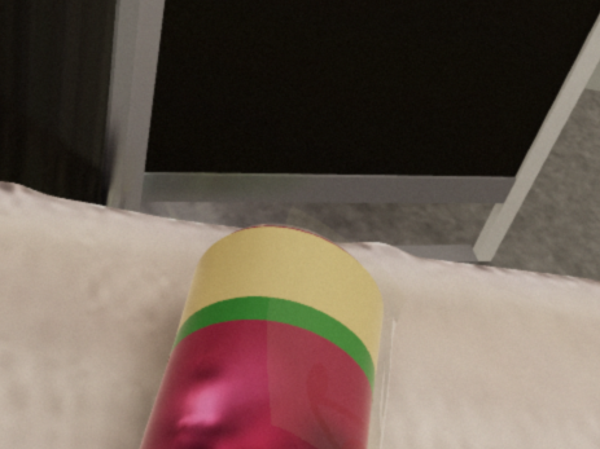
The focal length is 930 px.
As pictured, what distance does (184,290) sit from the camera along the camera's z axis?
28.4cm

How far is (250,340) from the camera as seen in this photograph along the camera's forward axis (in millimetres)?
212

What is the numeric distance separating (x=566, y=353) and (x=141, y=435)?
0.466ft

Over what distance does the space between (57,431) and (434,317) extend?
0.126m

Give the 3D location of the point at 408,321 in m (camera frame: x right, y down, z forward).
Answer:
(0.034, 0.031, 0.300)

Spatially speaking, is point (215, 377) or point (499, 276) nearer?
point (215, 377)

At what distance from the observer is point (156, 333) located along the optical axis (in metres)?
0.270

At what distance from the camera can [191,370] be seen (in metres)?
0.212

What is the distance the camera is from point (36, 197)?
0.295m

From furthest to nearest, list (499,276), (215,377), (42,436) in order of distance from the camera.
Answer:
(499,276) > (42,436) > (215,377)

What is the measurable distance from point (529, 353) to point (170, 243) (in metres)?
0.119

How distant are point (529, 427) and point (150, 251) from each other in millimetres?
125

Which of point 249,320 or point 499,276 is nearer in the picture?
point 249,320

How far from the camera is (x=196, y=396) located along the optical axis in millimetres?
204

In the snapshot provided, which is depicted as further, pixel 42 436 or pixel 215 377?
pixel 42 436

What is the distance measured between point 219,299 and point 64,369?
57mm

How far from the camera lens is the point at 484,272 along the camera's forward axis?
12.84 inches

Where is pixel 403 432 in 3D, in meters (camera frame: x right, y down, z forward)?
(0.029, 0.059, 0.270)

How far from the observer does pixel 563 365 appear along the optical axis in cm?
30.5

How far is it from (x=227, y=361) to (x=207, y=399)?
10 millimetres

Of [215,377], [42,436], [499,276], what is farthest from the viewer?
[499,276]

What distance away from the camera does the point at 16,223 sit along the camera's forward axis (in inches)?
11.16

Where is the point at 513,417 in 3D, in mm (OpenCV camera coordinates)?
(63, 57, 285)
